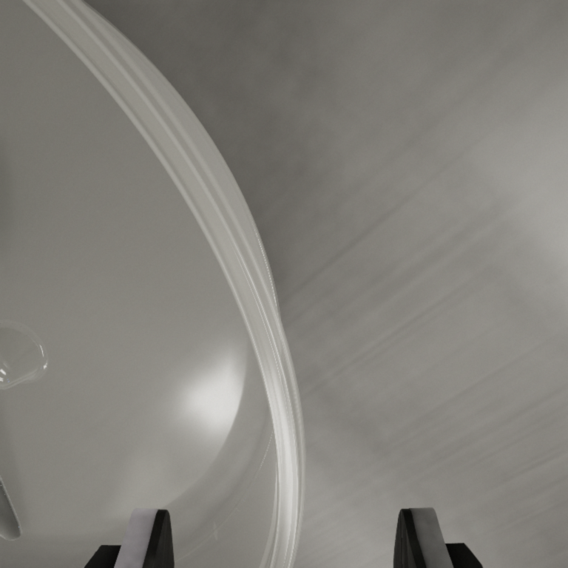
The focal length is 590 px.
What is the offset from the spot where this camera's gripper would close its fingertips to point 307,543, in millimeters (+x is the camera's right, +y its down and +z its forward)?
(9, 43, 89)

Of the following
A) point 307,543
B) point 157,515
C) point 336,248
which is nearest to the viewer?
point 157,515

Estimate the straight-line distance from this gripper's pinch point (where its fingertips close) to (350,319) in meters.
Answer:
0.067

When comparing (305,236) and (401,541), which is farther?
(305,236)

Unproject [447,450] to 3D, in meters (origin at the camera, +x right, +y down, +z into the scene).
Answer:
(0.051, 0.052, 0.184)

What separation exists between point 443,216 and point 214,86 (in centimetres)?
6.9

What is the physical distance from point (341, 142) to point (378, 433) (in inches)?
3.63

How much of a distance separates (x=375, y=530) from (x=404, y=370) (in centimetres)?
6.5

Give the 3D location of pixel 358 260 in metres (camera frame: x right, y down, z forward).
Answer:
(0.021, -0.007, 0.165)

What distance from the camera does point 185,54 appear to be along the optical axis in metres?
0.151

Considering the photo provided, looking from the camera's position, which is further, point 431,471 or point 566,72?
point 431,471

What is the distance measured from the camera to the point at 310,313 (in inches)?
6.85

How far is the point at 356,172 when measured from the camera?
0.155 meters

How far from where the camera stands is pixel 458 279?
16.1 centimetres

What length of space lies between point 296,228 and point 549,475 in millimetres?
109

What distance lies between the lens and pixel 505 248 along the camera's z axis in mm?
155

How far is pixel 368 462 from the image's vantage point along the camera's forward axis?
0.628 feet

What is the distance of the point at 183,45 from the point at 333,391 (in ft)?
0.357

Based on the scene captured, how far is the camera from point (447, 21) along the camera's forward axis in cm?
13.7

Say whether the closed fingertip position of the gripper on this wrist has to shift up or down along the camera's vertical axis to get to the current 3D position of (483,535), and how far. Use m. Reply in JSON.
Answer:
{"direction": "down", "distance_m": 0.033}

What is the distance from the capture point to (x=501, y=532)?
0.192 metres

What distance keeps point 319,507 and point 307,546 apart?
0.065ft

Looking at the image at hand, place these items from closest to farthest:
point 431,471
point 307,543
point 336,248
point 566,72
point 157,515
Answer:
point 157,515 → point 566,72 → point 336,248 → point 431,471 → point 307,543

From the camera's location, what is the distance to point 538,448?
0.581ft

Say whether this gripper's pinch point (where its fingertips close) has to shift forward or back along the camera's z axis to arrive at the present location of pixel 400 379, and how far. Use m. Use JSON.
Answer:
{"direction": "forward", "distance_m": 0.055}

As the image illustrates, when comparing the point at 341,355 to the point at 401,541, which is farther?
the point at 341,355

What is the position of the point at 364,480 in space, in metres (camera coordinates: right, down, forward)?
(0.027, 0.065, 0.195)
